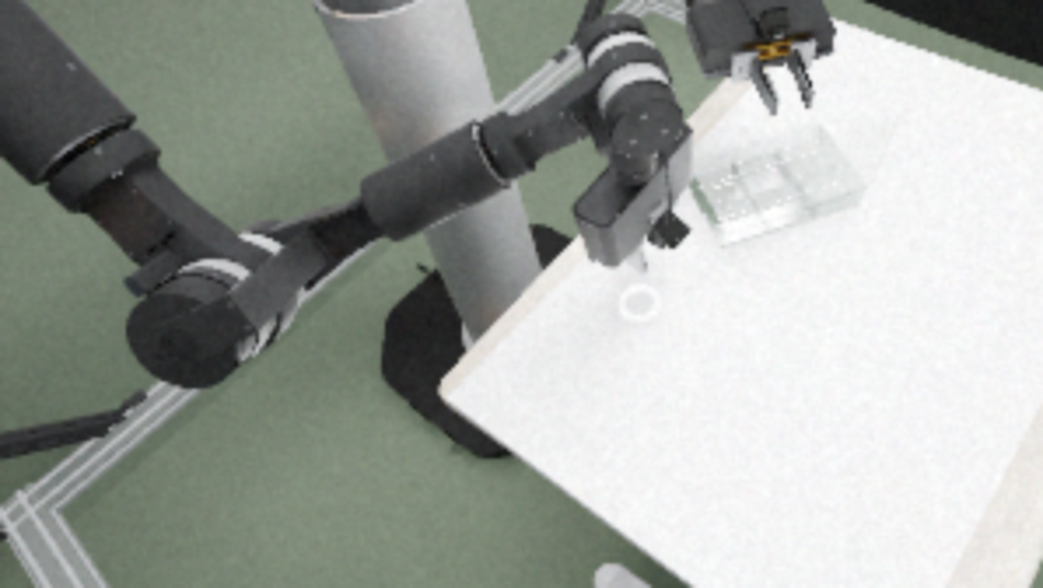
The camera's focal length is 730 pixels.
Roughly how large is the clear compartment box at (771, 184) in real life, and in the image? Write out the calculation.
True size ~ 23.1 cm
Edges: (696, 208), (888, 148)
Size in the image = sqrt((888 - 696)**2 + (208 - 148)**2) = 201 px
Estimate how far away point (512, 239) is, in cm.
122.4
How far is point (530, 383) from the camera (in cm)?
79.8
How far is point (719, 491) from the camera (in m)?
0.71
